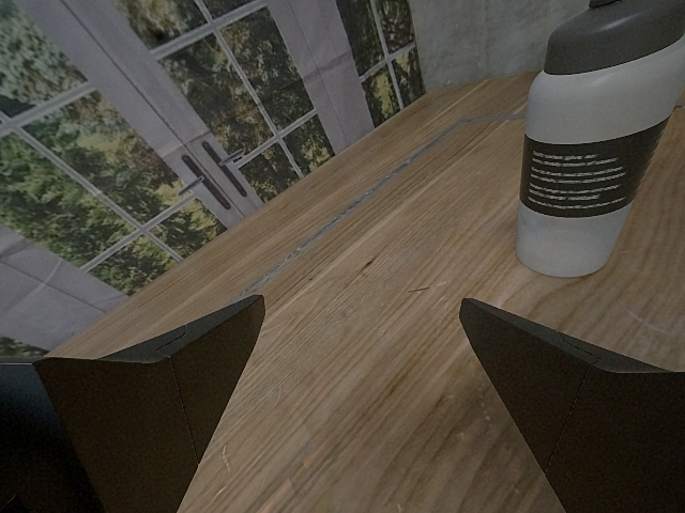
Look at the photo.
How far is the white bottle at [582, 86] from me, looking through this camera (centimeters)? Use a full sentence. In camera coordinates, the white bottle at [582, 86] has a depth of 11.7 centimeters.
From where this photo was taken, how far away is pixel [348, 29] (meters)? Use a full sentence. Seen from the camera, pixel [348, 29] lies at a depth of 0.561 meters.
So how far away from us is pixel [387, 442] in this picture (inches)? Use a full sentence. Seen from the camera, pixel [387, 442] lies at a depth of 6.4 inches.
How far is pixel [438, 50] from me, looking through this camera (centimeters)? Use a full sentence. In camera coordinates, pixel [438, 50] has a depth of 66.5 centimeters.
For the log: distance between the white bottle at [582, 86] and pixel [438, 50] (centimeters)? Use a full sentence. From the white bottle at [582, 86] to pixel [438, 50] it is 74.3 centimeters.
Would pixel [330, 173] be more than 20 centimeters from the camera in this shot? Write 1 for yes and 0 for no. 1
